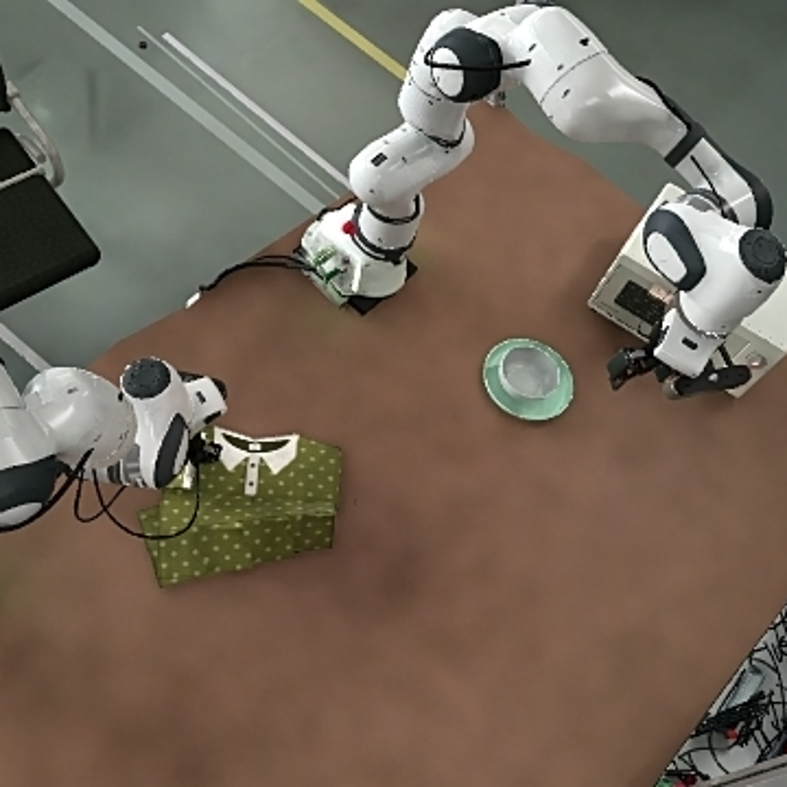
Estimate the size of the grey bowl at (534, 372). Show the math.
True size ≈ 11.7 cm
Edge pixels: (507, 353), (549, 395)
Size in pixels = √((549 - 507)² + (395 - 353)²) = 59 px
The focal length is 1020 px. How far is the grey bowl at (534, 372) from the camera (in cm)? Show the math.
Depth = focal length · true size / size in pixels = 1020 · 11.7 / 59 = 202.3 cm
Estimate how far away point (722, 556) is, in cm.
190.9
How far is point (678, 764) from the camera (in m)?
1.711
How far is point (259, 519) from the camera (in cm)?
173.6
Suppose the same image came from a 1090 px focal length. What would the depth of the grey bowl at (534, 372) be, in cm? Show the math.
Depth = focal length · true size / size in pixels = 1090 · 11.7 / 59 = 216.2 cm
